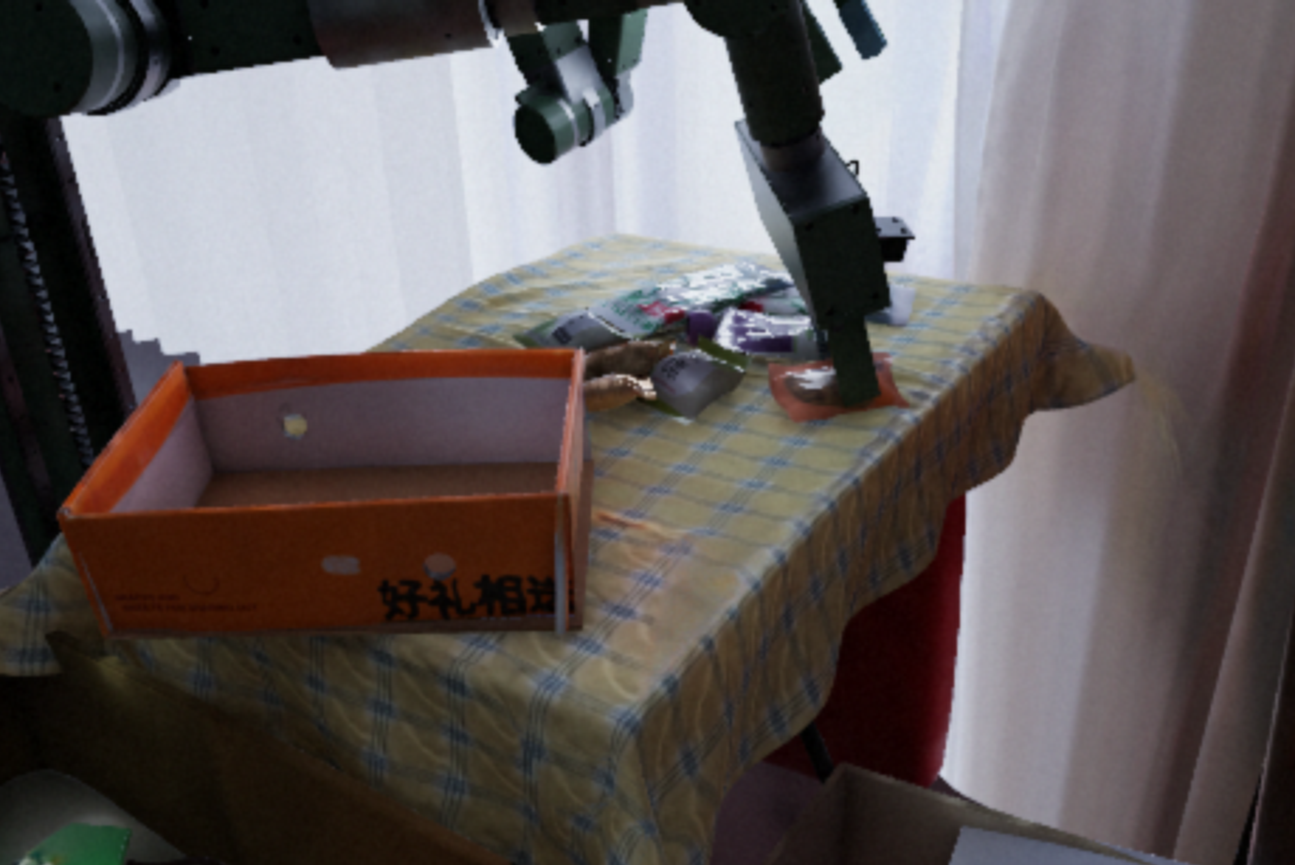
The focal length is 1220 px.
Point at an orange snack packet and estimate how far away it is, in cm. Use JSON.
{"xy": [798, 393], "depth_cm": 79.1}
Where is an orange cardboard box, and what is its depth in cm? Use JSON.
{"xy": [499, 455], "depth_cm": 76.0}
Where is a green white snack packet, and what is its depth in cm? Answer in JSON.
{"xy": [702, 387], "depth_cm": 81.6}
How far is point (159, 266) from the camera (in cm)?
247.6
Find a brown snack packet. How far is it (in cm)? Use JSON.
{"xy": [598, 398], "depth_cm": 81.0}
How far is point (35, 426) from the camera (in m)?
1.249
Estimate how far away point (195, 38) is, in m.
0.647
